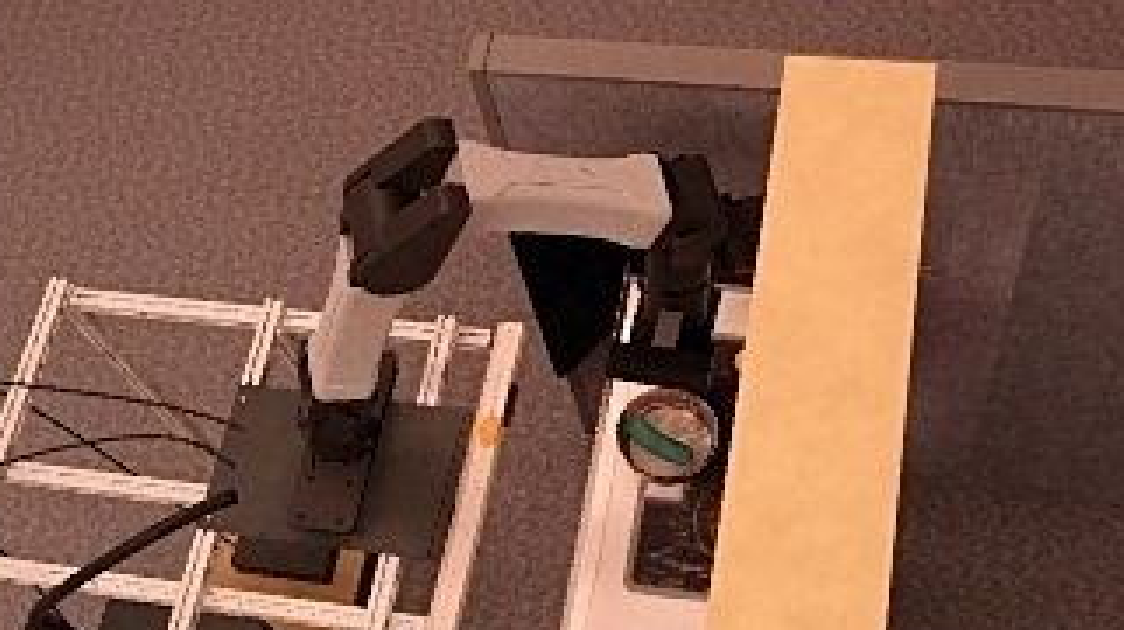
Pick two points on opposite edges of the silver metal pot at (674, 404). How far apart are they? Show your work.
Physical size ~ 9.9 cm
Edge pixels: (616, 437), (717, 437)
Apparent size = 717 - 616 = 101 px
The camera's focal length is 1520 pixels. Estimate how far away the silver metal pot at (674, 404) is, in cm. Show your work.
Depth = focal length * physical size / apparent size = 1520 * 9.9 / 101 = 149.0 cm
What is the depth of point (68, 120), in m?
2.62
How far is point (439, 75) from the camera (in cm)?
255.2
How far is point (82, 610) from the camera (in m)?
2.20
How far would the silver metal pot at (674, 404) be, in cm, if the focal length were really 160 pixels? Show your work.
Depth = focal length * physical size / apparent size = 160 * 9.9 / 101 = 15.7 cm
